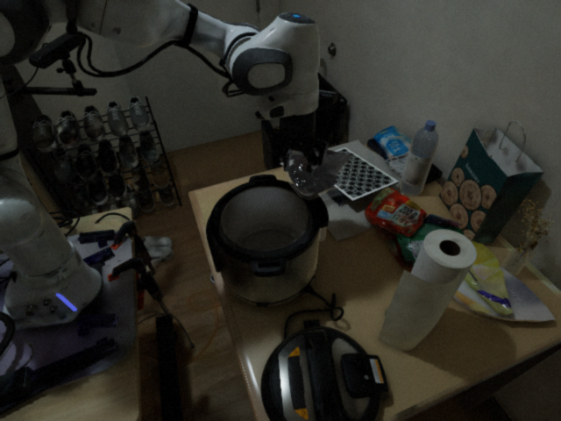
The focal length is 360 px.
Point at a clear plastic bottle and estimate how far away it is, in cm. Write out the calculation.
Position in the image: (412, 180)
Edge pixels: (407, 194), (432, 120)
Span in pixels = √((432 − 407)² + (194 − 120)²) = 78 px
Actual span ≈ 26.9 cm
Depth = focal length × actual span / span in pixels = 360 × 26.9 / 78 = 124.2 cm
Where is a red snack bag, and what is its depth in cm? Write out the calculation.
Position in the image: (408, 215)
Edge pixels: (373, 199), (417, 229)
Span in pixels = √((417 − 373)² + (229 − 199)²) = 53 px
Actual span ≈ 16.8 cm
Depth = focal length × actual span / span in pixels = 360 × 16.8 / 53 = 114.1 cm
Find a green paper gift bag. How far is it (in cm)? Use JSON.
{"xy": [505, 181], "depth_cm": 91.7}
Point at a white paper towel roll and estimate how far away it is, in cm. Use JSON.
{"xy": [455, 252], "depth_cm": 75.9}
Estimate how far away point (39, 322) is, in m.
0.85
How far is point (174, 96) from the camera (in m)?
2.49
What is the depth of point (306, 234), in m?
0.89
